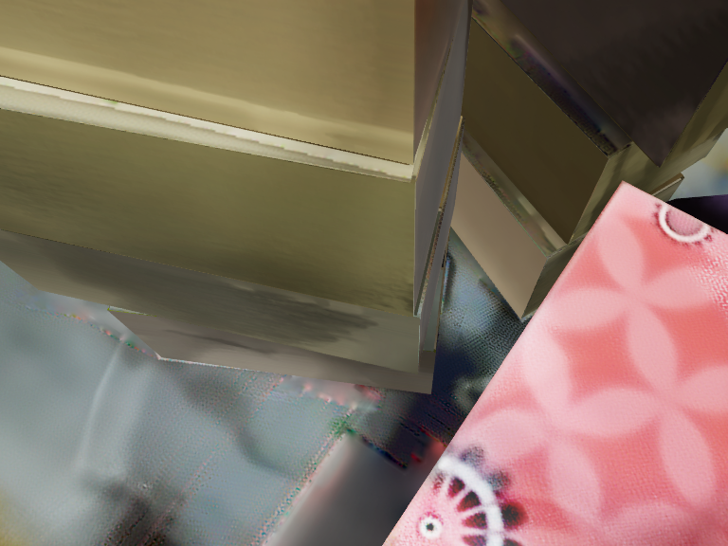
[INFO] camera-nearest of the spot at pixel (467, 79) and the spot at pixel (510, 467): the spot at pixel (510, 467)
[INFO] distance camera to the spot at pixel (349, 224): 54.5cm
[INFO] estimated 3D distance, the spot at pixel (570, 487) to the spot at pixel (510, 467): 3.4cm
